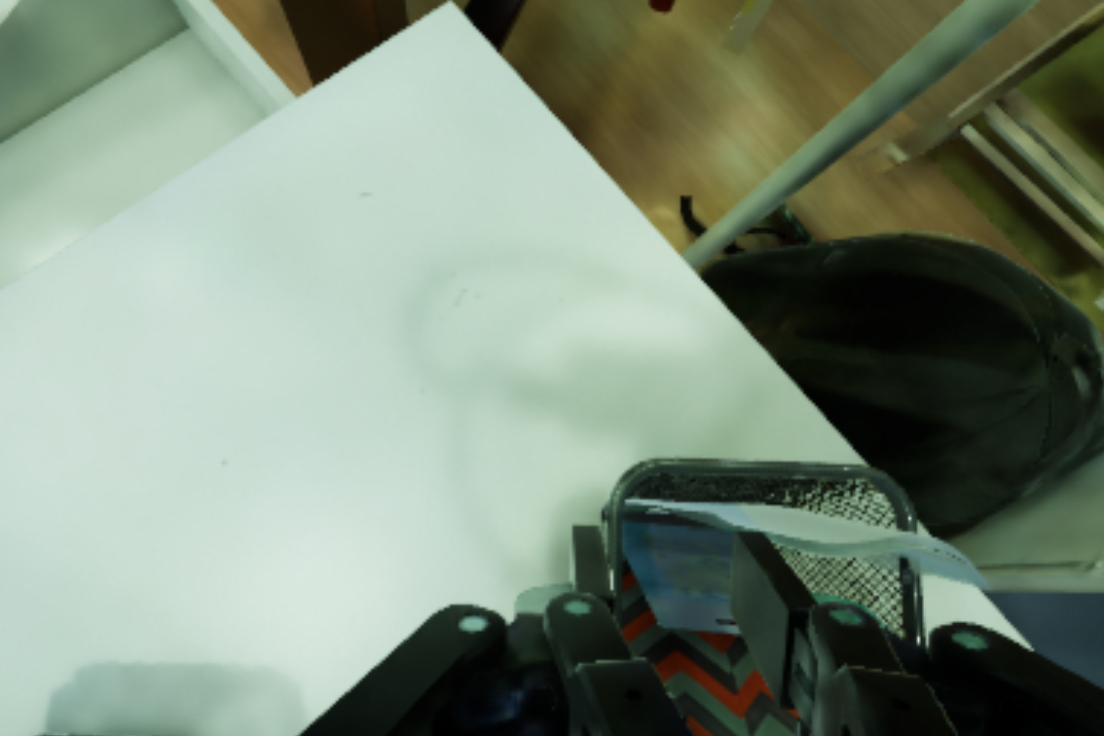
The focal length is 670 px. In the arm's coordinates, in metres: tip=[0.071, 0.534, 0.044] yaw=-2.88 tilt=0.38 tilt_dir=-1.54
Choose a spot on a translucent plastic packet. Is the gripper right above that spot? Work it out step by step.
Translucent plastic packet: at (865, 535)
Where the gripper would land: (609, 548)
Gap right in the image ≈ 0.056 m
Gap up in the image ≈ 0.009 m
Image right, in the arm's axes = (cos(yaw), sin(yaw)) = (cos(-2.88), sin(-2.88)) = (-0.966, -0.259)
Image up, in the arm's axes = (-sin(yaw), cos(yaw)) = (0.259, -0.966)
Move = gap right · image right + gap up · image up = 0.056 · (-0.966, -0.259) + 0.009 · (0.259, -0.966) = (-0.052, -0.023) m
Goal = tip + move = (0.071, 0.534) + (-0.052, -0.023) = (0.019, 0.511) m
Length of the move = √((-0.052)² + (-0.023)²) = 0.057 m
Lined up (within 0.02 m)? 0.057 ≥ 0.02, so no
